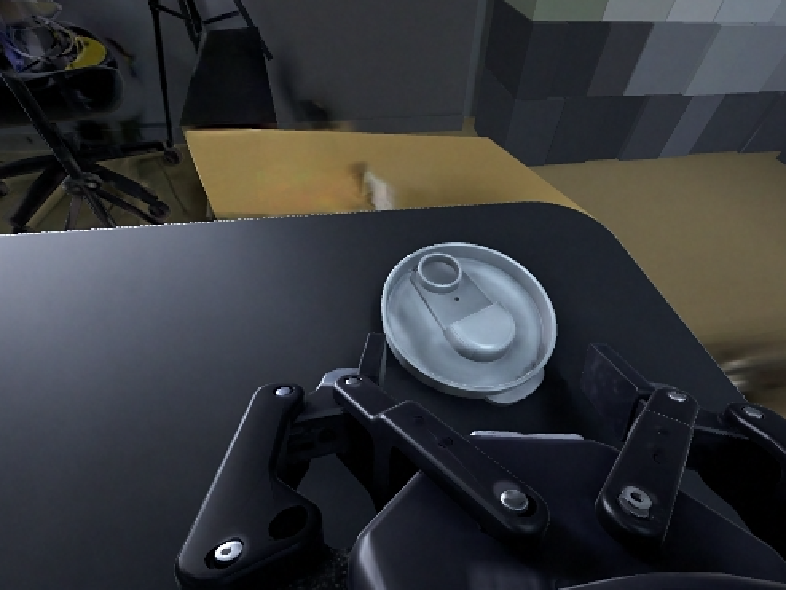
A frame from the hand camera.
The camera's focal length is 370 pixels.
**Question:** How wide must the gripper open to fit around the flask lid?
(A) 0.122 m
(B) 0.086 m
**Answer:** B

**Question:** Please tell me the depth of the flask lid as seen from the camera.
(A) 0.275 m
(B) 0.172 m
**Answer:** B

